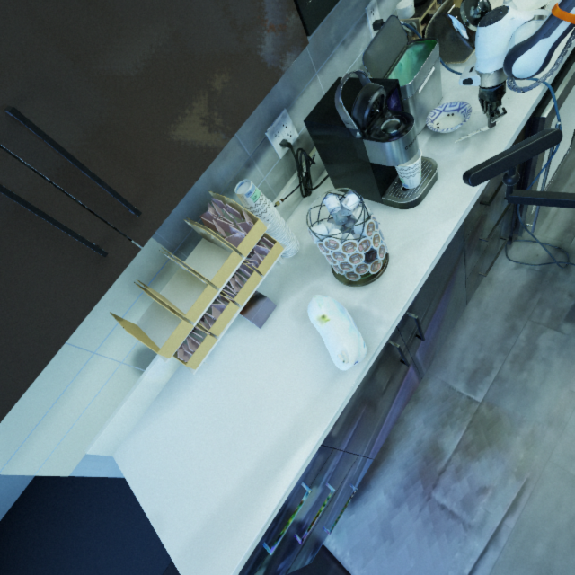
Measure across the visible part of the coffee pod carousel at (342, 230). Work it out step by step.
Real span ≈ 31.6 cm
Endpoints: (324, 193), (369, 283)
Span in the image = √((369 - 324)² + (283 - 193)²) = 101 px
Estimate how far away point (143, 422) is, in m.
1.232
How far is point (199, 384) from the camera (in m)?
1.204
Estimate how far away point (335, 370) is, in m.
1.012
